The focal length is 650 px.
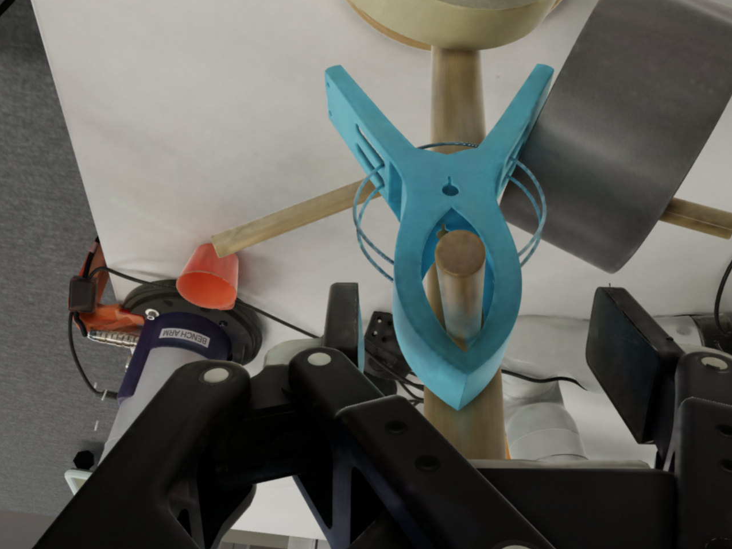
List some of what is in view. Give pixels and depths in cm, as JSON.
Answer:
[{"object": "red cup", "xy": [196, 282], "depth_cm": 65.2}, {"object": "blue clamp", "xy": [429, 196], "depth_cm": 18.8}]

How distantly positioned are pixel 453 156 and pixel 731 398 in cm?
11.0

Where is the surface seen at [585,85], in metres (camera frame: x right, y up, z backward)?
(0.069, 0.060, -0.205)

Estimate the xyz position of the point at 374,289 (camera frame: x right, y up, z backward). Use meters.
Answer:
(0.009, -0.015, -0.674)

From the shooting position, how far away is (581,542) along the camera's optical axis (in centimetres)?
8.3

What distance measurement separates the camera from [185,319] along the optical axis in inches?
27.31

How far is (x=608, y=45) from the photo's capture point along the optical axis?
204 mm

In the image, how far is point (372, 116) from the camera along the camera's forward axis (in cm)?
20.8

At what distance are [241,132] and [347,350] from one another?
1.408ft

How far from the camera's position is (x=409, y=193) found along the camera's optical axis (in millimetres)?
189

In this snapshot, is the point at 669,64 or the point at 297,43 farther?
the point at 297,43

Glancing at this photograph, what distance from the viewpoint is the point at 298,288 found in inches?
26.87

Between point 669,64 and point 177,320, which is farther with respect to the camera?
point 177,320

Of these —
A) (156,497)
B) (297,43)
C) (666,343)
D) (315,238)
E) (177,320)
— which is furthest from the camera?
(177,320)

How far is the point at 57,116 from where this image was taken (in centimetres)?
147.0

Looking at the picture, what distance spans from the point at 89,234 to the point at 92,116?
1.36 metres

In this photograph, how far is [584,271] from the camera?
0.63 meters

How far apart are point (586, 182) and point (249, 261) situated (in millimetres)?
479
